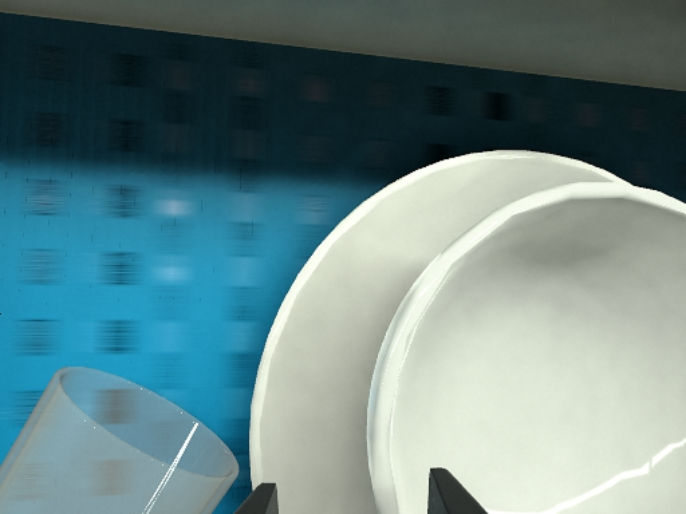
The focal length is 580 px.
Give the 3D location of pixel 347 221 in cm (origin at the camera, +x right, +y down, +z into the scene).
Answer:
(0.1, -0.9, 15.4)

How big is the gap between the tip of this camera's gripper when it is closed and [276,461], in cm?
4.5

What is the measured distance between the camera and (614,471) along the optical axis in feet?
0.555

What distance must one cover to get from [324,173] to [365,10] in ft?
0.155

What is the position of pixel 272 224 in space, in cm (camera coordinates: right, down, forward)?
(-2.1, -1.0, 17.1)

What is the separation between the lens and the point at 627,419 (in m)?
0.172

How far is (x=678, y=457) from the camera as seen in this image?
16.4 centimetres

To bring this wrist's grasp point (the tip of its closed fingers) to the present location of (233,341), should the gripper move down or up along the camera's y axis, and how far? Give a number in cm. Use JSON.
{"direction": "up", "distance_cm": 2.1}

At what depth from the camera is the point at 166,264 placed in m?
0.164

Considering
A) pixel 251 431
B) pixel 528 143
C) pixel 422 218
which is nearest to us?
pixel 251 431

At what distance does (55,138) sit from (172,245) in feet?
0.140

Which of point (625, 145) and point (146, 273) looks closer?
point (146, 273)

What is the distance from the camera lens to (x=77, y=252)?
0.158m

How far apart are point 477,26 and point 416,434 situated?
115mm

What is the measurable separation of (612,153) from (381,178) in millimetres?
85

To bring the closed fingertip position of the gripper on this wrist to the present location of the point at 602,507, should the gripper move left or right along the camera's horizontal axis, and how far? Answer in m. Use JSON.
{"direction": "right", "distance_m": 0.072}

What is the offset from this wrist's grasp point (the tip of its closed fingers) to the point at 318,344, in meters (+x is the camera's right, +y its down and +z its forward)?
(-0.009, -0.022, 0.049)

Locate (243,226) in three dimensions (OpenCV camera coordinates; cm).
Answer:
(-2.9, -0.9, 16.9)

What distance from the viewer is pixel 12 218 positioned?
15.5 cm

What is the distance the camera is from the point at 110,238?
161 millimetres

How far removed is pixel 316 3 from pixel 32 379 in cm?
12.5

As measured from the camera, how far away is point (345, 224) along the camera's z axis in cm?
15.4

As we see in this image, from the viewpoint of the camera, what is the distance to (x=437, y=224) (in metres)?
0.168

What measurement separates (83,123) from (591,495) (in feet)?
0.589

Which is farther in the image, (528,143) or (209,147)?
(528,143)

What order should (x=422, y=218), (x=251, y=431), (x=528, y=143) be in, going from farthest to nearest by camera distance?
(x=528, y=143) > (x=422, y=218) > (x=251, y=431)

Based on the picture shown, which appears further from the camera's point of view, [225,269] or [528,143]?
[528,143]
